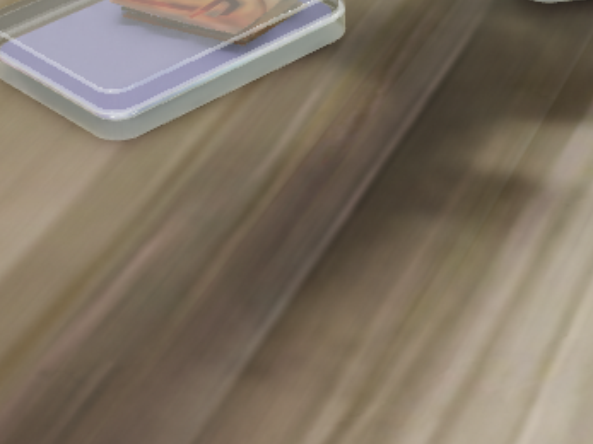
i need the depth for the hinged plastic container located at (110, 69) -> 47 cm
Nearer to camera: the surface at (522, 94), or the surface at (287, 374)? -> the surface at (287, 374)
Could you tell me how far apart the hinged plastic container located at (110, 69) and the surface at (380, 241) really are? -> 9 cm
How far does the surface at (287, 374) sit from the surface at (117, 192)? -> 8 cm
